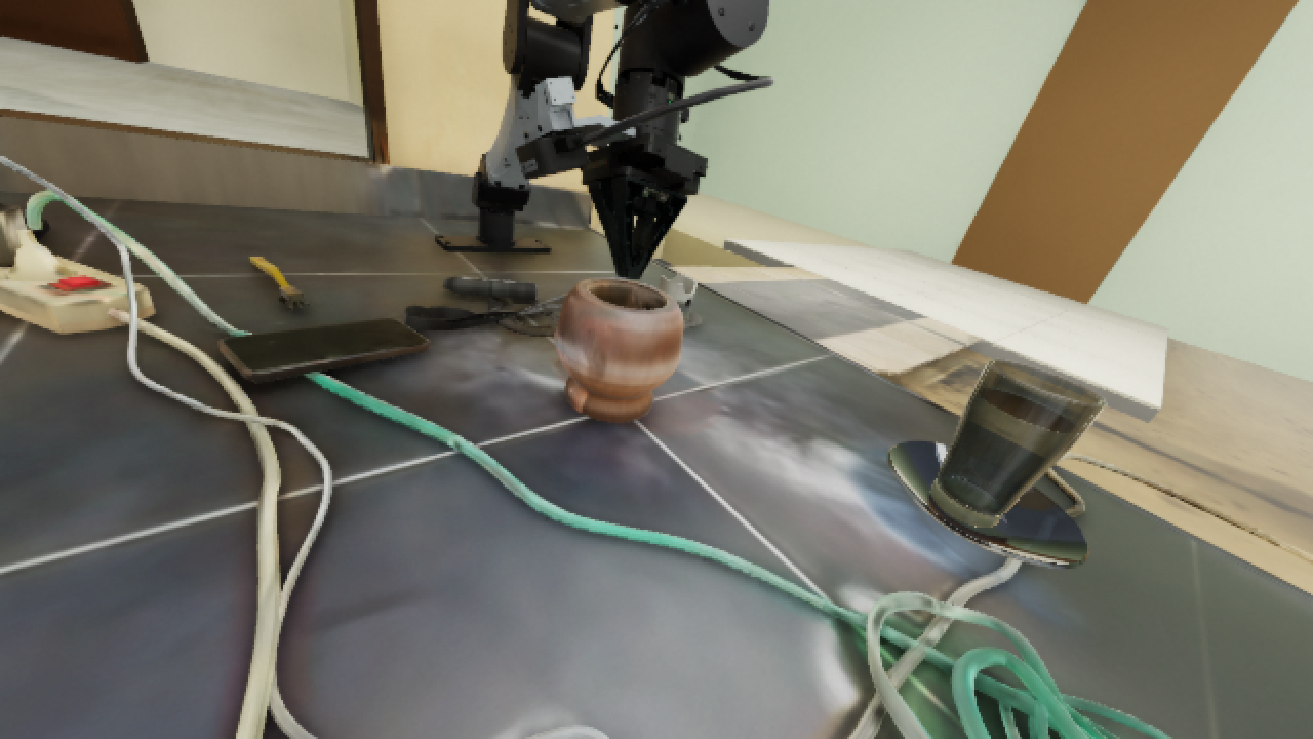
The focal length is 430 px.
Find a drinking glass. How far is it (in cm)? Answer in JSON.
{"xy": [1051, 409], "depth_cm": 30.2}
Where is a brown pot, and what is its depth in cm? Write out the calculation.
Location: (606, 366)
Opposite edges: (554, 338), (678, 363)
Size in pixels = √((678 − 554)² + (363 − 338)²) = 126 px
Actual size ≈ 11.2 cm
Depth = focal length × actual size ÷ size in pixels = 430 × 11.2 ÷ 126 = 38.2 cm
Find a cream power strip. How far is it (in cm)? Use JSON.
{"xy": [99, 288], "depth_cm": 36.9}
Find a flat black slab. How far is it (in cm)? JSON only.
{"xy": [261, 347], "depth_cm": 35.8}
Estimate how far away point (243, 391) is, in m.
0.325
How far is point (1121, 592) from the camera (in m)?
0.335
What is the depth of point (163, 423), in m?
0.289
